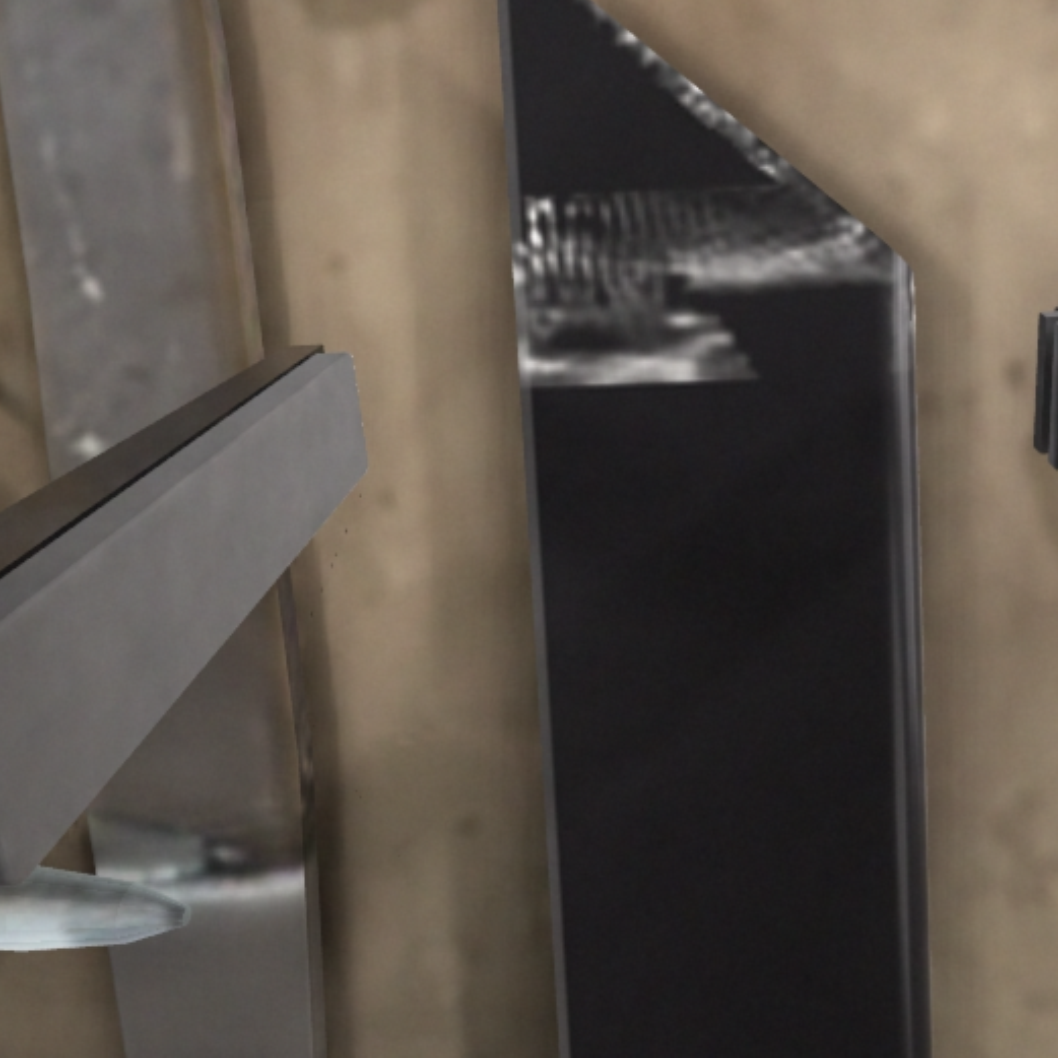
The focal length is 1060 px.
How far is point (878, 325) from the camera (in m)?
0.109
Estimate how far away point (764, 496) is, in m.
0.111
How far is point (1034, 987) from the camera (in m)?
0.131
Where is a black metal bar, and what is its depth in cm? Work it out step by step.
Pixel: (665, 551)
Edges: (526, 499), (919, 476)
Apparent size = sqrt((919 - 526)**2 + (499 - 476)**2) = 394 px
Actual size ~ 4.2 cm
Distance = focal length * actual size / apparent size = 1060 * 4.2 / 394 = 11.3 cm
